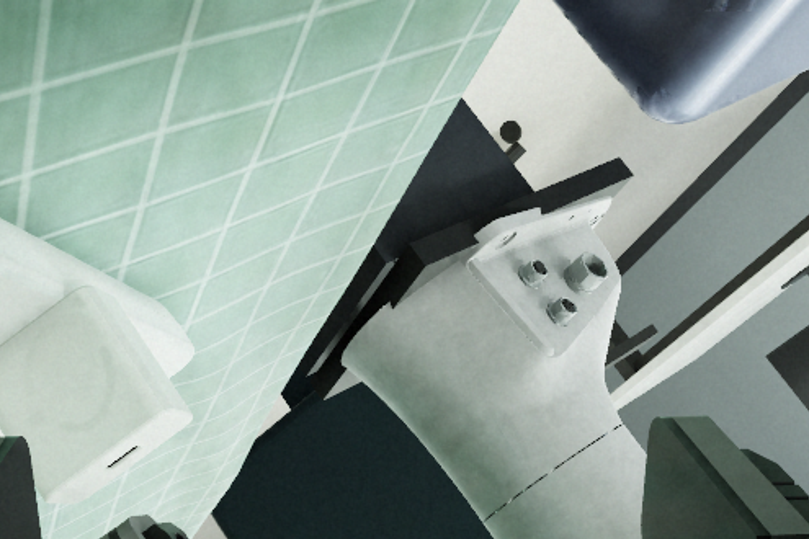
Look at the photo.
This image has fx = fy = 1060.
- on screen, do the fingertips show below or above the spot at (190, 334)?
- Below
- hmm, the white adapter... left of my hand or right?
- Left
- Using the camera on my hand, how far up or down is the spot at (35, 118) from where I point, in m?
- 0.032 meters up
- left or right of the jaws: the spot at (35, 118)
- Left
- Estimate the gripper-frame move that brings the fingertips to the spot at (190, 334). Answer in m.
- 0.066 meters left, 0.090 meters down, 0.355 meters forward
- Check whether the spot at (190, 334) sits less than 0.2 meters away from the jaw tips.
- Nope
